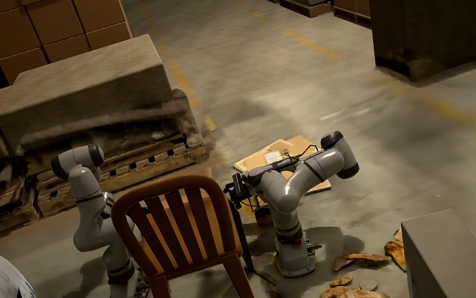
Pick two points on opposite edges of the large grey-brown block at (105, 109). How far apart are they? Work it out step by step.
Real size ≈ 102.9 cm
Endpoints: (8, 141), (171, 88)
Size in pixels = sqrt((171 - 8)^2 + (141 - 88)^2) = 171 px
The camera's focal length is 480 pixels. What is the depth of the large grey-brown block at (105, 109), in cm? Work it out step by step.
Depth = focal length * real size / size in pixels = 480 * 102.9 / 171 = 288.8 cm
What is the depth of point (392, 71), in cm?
363.2
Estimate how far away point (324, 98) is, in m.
3.564
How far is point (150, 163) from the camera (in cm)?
309.9
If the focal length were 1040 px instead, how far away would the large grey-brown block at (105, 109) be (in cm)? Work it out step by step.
Depth = focal length * real size / size in pixels = 1040 * 102.9 / 171 = 625.8 cm
